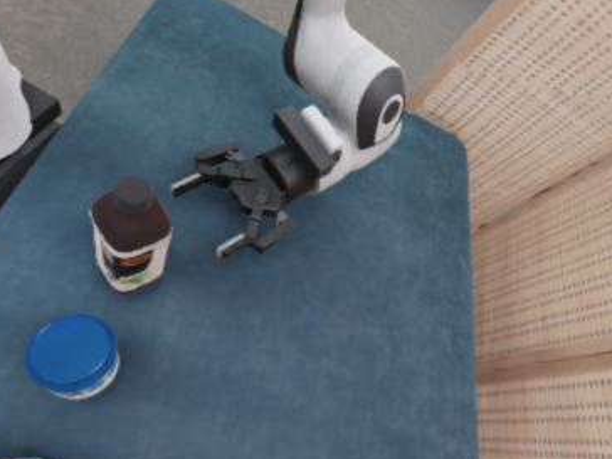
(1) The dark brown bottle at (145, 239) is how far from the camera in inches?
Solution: Looks like 13.6 inches.
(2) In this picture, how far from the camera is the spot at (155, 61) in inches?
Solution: About 25.1 inches from the camera.
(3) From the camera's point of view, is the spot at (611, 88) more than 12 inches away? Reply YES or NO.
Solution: YES
